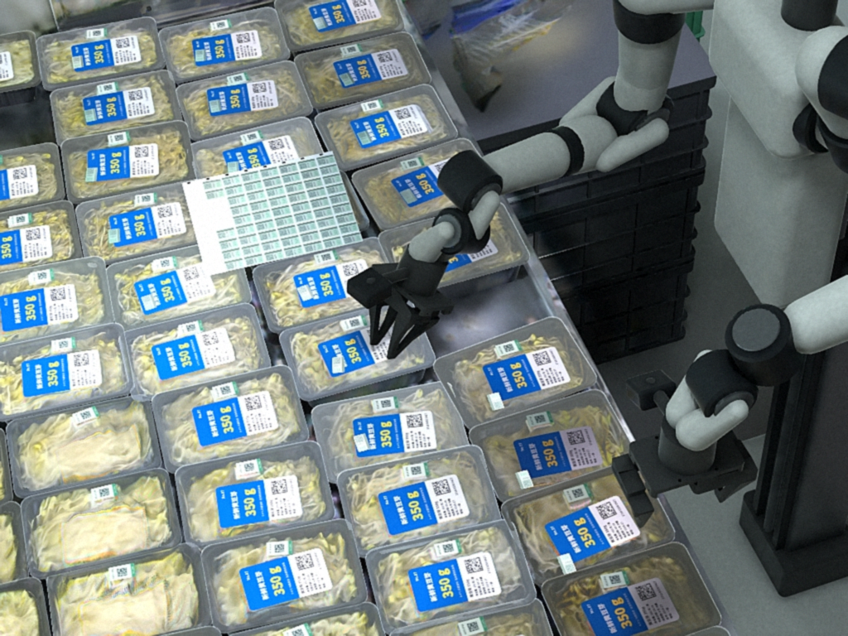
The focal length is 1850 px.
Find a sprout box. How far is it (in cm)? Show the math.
Location: (88, 596)
Opposite edges: (50, 613), (205, 582)
Size in the image = sqrt((205 - 50)^2 + (613 - 582)^2) = 158 px
Physical size: about 18.2 cm
Distance = focal length * physical size / size in the image = 1850 * 18.2 / 158 = 213.1 cm
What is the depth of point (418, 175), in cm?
258.2
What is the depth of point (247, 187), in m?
2.578
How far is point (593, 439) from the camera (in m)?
2.283
